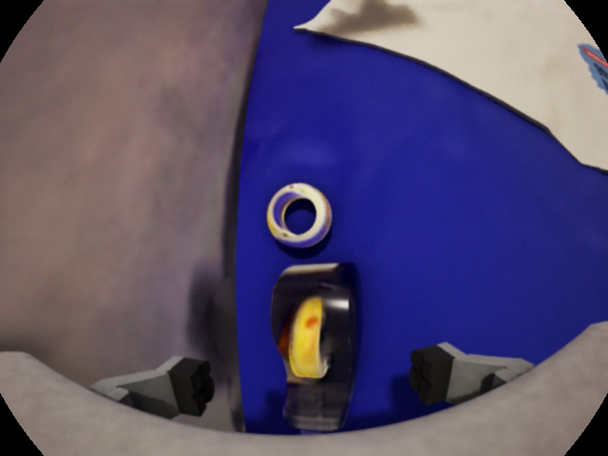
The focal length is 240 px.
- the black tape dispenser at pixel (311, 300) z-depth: 12 cm.
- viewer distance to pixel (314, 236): 15 cm.
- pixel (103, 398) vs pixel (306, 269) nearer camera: Pixel (103, 398).
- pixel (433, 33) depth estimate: 14 cm.
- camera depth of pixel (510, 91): 12 cm.
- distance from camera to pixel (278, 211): 15 cm.
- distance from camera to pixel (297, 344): 10 cm.
